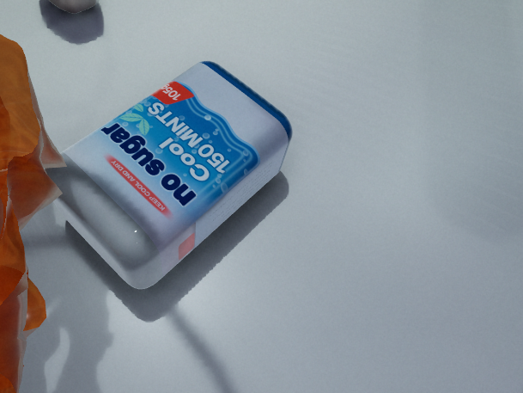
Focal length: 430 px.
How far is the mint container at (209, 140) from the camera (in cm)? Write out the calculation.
Real size ≈ 9.4 cm
Edges: (85, 239), (251, 88)
Apparent size = √((251 - 85)² + (239 - 88)²) = 224 px
Distance = focal length × real size / apparent size = 430 × 9.4 / 224 = 18.0 cm
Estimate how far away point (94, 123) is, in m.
0.225
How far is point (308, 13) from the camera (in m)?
0.274
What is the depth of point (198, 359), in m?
0.172
